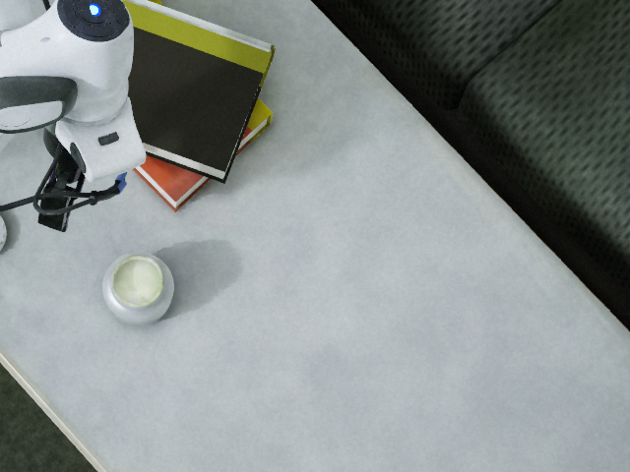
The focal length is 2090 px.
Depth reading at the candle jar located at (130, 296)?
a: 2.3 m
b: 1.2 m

a

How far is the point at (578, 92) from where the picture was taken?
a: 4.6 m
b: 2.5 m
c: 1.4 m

b

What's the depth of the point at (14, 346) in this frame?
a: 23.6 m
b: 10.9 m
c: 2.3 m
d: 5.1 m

c

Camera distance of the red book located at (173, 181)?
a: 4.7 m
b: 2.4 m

b

